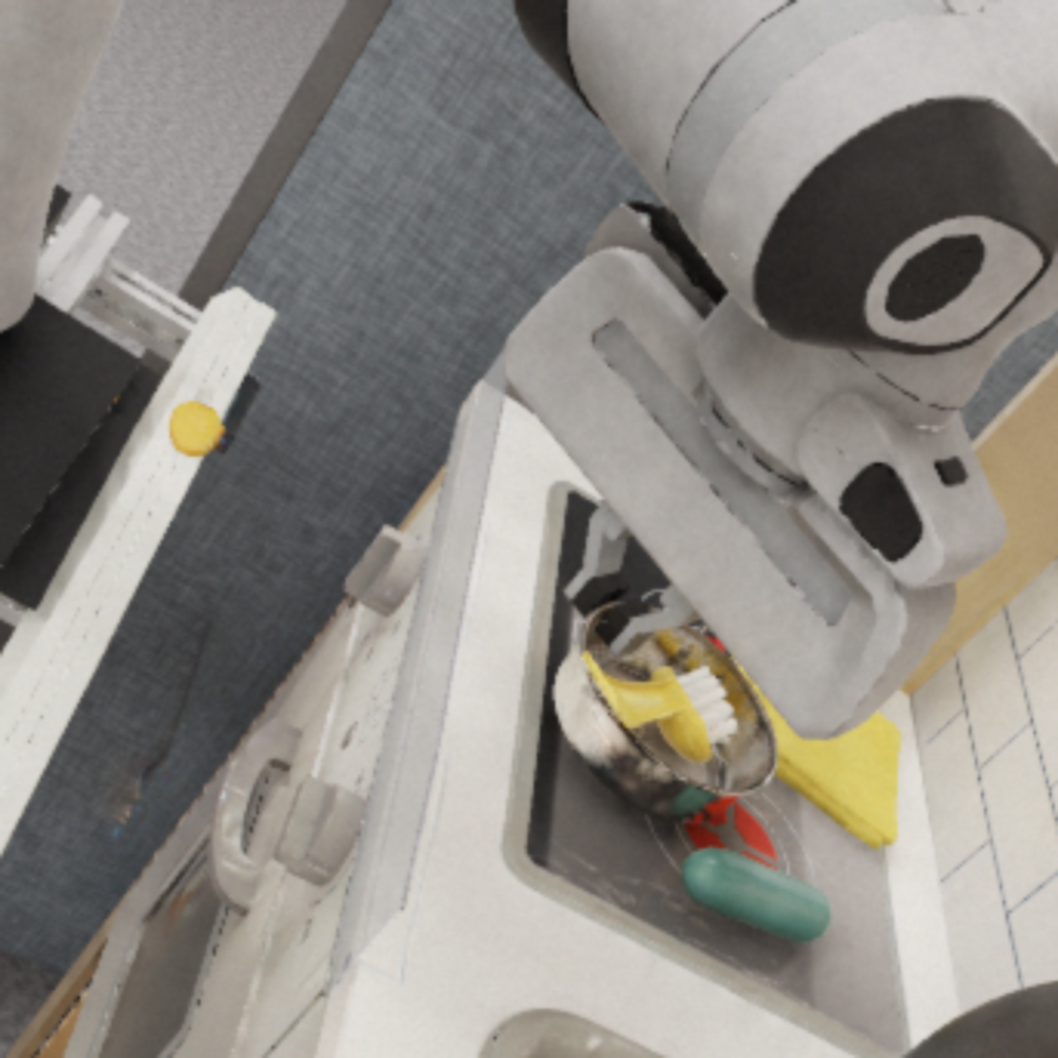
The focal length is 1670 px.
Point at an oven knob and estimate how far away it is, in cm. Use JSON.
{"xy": [384, 566], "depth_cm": 78.7}
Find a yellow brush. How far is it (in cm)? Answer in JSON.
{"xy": [658, 698], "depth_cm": 64.9}
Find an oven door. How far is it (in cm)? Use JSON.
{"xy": [134, 1025], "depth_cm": 83.2}
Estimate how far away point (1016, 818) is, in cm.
76.4
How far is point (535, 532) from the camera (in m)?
0.78
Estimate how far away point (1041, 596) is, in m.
0.84
